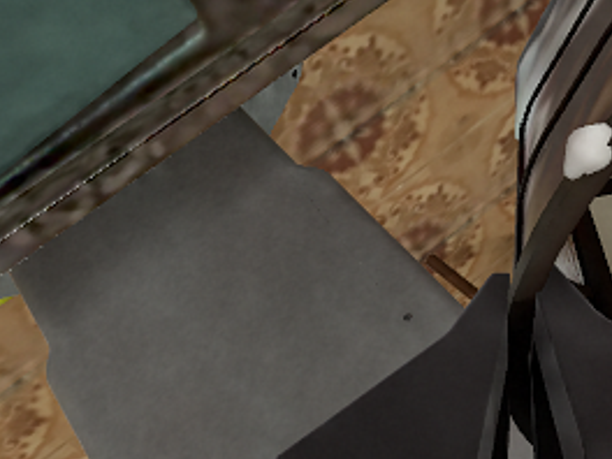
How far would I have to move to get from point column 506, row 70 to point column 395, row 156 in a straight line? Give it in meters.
0.29 m
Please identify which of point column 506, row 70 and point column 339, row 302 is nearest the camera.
Point column 339, row 302
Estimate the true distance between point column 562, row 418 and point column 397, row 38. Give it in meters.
1.66 m
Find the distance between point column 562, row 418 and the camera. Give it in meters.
0.10 m
